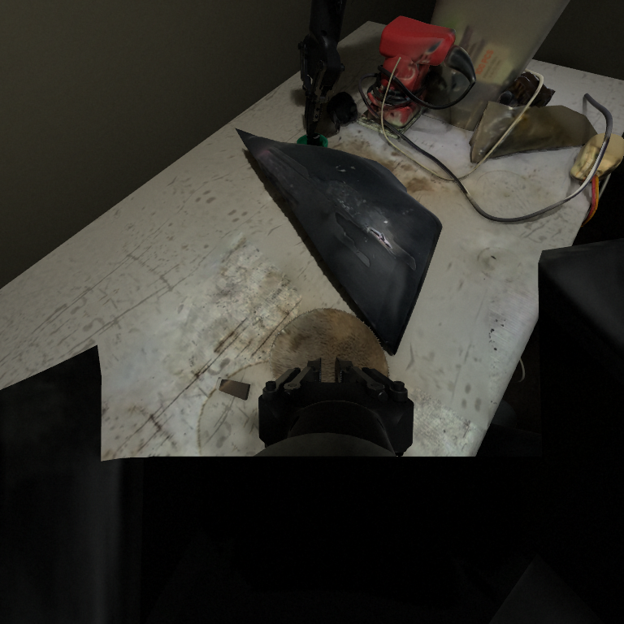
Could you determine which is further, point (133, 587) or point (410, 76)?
point (410, 76)

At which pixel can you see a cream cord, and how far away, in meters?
(521, 114), 0.356 meters

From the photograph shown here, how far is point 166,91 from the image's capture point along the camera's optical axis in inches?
18.81

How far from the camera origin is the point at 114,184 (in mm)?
497

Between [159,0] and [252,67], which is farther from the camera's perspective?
[252,67]

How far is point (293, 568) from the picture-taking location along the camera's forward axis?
0.016 m

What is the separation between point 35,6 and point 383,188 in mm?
608

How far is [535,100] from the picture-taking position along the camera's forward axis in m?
0.376

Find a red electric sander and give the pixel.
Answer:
(404, 34)

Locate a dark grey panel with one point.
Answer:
(369,210)

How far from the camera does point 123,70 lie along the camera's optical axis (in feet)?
1.357

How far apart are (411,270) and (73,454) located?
0.940 ft

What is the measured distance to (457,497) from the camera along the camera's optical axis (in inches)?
0.60

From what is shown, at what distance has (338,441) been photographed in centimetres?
4.9

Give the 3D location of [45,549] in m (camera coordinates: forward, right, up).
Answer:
(0.012, -0.016, -0.014)

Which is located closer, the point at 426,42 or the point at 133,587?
the point at 133,587

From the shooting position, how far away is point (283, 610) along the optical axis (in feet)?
0.052

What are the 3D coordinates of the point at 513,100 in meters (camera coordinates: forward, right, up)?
(0.374, 0.371, 0.390)

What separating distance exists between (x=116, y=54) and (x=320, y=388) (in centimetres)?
72.4

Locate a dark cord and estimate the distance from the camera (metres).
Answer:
[603, 148], 0.323 metres

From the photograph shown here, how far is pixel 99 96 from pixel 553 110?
0.898m
